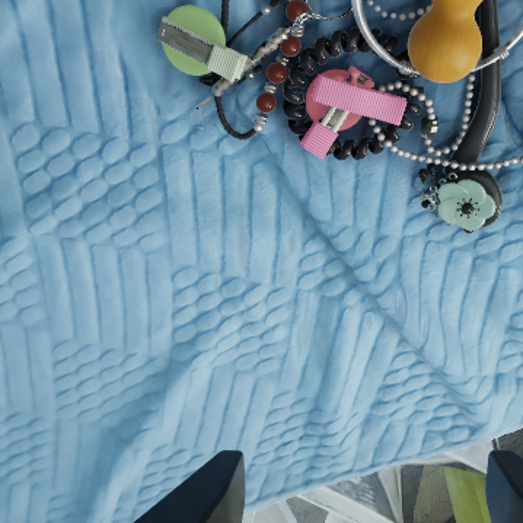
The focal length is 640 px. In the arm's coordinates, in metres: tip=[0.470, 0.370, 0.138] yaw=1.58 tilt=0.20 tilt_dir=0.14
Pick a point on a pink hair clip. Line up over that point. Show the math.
Pink hair clip: at (362, 93)
Going straight down, the gripper lands at: (341, 122)
Gap right in the picture ≈ 0.008 m
Gap up in the picture ≈ 0.013 m
Picture right, in the arm's axes = (cos(yaw), sin(yaw)) = (cos(1.58), sin(1.58)) = (-0.009, 1.000)
Picture up, in the arm's axes = (-sin(yaw), cos(yaw)) = (-1.000, -0.009)
Move = gap right * picture right + gap up * picture up = 0.008 * (-0.009, 1.000) + 0.013 * (-1.000, -0.009) = (-0.013, 0.008) m
Target = tip + move = (0.470, 0.370) + (-0.013, 0.008) = (0.457, 0.378) m
Distance to move = sqrt((-0.013)^2 + 0.008^2) = 0.015 m
Already lined up (within 0.02 m)? 0.015 < 0.02, so yes
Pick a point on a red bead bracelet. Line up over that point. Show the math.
Red bead bracelet: at (295, 45)
Going straight down, the gripper lands at: (341, 122)
Gap right in the picture ≈ -0.017 m
Gap up in the picture ≈ 0.030 m
Picture right, in the arm's axes = (cos(yaw), sin(yaw)) = (cos(1.58), sin(1.58)) = (-0.009, 1.000)
Picture up, in the arm's axes = (-sin(yaw), cos(yaw)) = (-1.000, -0.009)
Move = gap right * picture right + gap up * picture up = -0.017 * (-0.009, 1.000) + 0.030 * (-1.000, -0.009) = (-0.030, -0.017) m
Target = tip + move = (0.470, 0.370) + (-0.030, -0.017) = (0.440, 0.353) m
Distance to move = sqrt((-0.030)^2 + (-0.017)^2) = 0.034 m
Already lined up (within 0.02 m)? 0.034 >= 0.02, so no
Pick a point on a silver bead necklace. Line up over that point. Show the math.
Silver bead necklace: at (431, 127)
Going straight down, the gripper lands at: (341, 122)
Gap right in the picture ≈ 0.036 m
Gap up in the picture ≈ -0.002 m
Picture right, in the arm's axes = (cos(yaw), sin(yaw)) = (cos(1.58), sin(1.58)) = (-0.009, 1.000)
Picture up, in the arm's axes = (-sin(yaw), cos(yaw)) = (-1.000, -0.009)
Move = gap right * picture right + gap up * picture up = 0.036 * (-0.009, 1.000) + (-0.002) * (-1.000, -0.009) = (0.002, 0.036) m
Target = tip + move = (0.470, 0.370) + (0.002, 0.036) = (0.472, 0.406) m
Distance to move = sqrt(0.002^2 + 0.036^2) = 0.036 m
Already lined up (within 0.02 m)? 0.036 >= 0.02, so no
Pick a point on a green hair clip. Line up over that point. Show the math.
Green hair clip: at (193, 54)
Going straight down, the gripper lands at: (341, 122)
Gap right in the picture ≈ -0.054 m
Gap up in the picture ≈ 0.027 m
Picture right, in the arm's axes = (cos(yaw), sin(yaw)) = (cos(1.58), sin(1.58)) = (-0.009, 1.000)
Picture up, in the arm's axes = (-sin(yaw), cos(yaw)) = (-1.000, -0.009)
Move = gap right * picture right + gap up * picture up = -0.054 * (-0.009, 1.000) + 0.027 * (-1.000, -0.009) = (-0.027, -0.054) m
Target = tip + move = (0.470, 0.370) + (-0.027, -0.054) = (0.443, 0.316) m
Distance to move = sqrt((-0.027)^2 + (-0.054)^2) = 0.060 m
Already lined up (within 0.02 m)? 0.060 >= 0.02, so no
